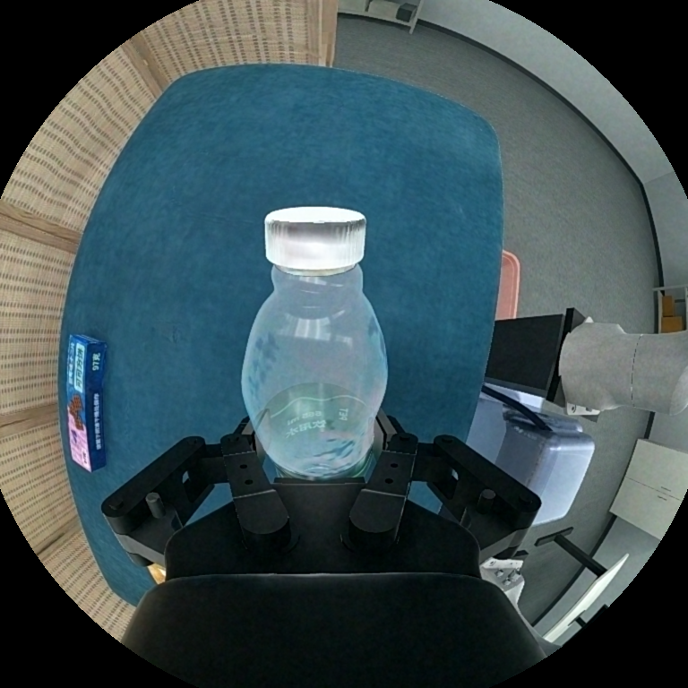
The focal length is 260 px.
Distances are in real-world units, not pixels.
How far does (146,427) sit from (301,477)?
0.313 metres

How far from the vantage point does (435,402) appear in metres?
0.313

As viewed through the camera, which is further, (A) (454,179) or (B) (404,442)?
(A) (454,179)

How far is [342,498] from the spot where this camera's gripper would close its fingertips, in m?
0.079

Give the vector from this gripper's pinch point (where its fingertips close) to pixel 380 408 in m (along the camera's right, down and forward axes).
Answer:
(0.035, -0.010, -0.001)

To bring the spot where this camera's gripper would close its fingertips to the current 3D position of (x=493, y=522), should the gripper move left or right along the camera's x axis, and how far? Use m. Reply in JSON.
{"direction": "right", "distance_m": 0.061}

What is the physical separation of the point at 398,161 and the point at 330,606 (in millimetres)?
417

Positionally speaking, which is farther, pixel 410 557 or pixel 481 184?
pixel 481 184

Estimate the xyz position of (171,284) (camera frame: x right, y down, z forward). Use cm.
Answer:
(-22.6, -7.8, 27.8)

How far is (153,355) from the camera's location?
0.911ft

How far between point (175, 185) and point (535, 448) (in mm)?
731

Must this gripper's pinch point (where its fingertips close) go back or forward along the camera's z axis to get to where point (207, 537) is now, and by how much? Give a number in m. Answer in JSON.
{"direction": "back", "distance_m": 0.100}

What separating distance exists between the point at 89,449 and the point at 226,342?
1.000 feet

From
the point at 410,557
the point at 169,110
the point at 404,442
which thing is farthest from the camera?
the point at 169,110

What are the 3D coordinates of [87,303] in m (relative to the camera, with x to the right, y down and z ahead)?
(-0.411, -0.065, 0.261)

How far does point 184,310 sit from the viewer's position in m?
0.281

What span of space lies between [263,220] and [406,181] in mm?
203

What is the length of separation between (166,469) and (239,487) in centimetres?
3.4

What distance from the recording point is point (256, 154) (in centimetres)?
28.4

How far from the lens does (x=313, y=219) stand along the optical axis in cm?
6.1

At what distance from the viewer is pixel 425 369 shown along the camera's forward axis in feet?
1.020

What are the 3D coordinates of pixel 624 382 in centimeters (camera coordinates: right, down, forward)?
(38.8, 5.4, 19.8)

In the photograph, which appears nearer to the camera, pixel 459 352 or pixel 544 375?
pixel 459 352

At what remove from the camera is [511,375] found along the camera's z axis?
43.7cm

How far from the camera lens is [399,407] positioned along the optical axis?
1.013ft

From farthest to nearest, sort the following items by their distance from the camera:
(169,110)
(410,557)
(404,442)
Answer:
(169,110), (404,442), (410,557)

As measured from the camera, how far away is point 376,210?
30.1 centimetres
